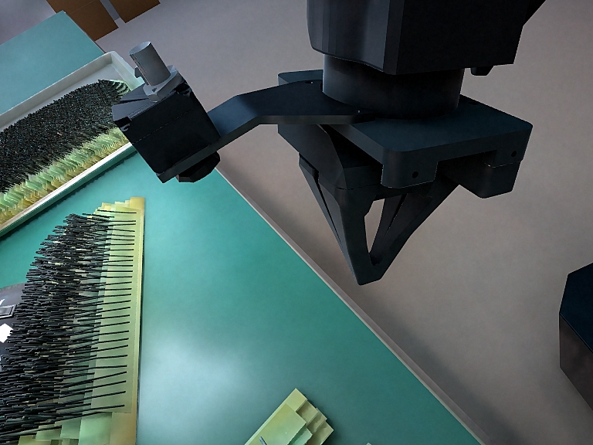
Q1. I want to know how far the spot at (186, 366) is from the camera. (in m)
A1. About 0.340 m

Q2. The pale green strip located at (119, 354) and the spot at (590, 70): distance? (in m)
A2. About 1.780 m

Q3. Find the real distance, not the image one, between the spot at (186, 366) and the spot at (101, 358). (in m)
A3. About 0.074 m

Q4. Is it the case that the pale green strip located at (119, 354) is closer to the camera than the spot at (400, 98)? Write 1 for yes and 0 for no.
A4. 0

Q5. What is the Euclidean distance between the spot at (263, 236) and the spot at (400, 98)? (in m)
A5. About 0.270 m

